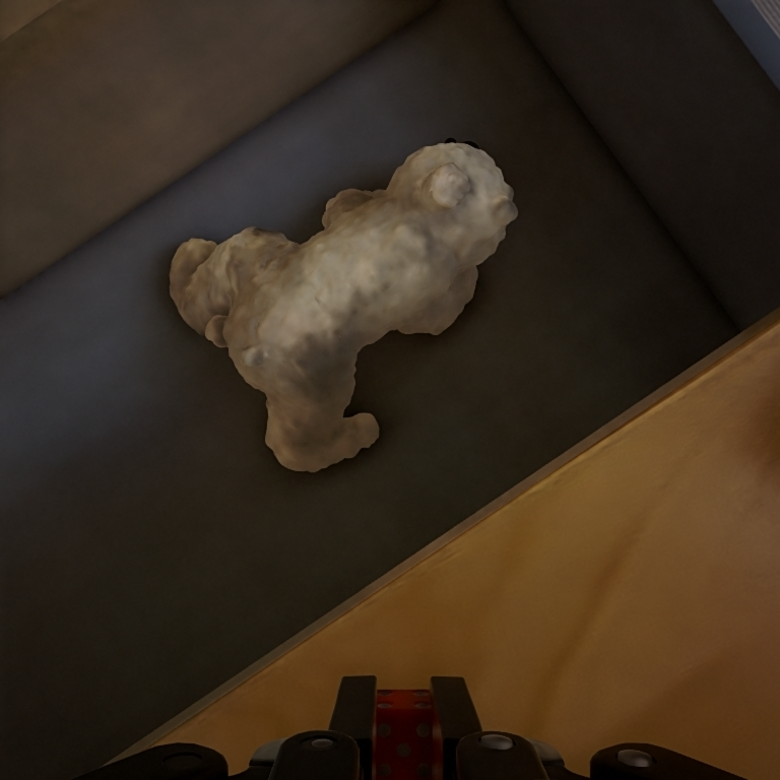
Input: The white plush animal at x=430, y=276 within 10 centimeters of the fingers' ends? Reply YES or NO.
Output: NO.
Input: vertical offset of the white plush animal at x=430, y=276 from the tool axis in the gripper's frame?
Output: Up 13.8 centimeters.
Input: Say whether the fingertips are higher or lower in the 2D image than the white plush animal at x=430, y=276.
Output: Lower.
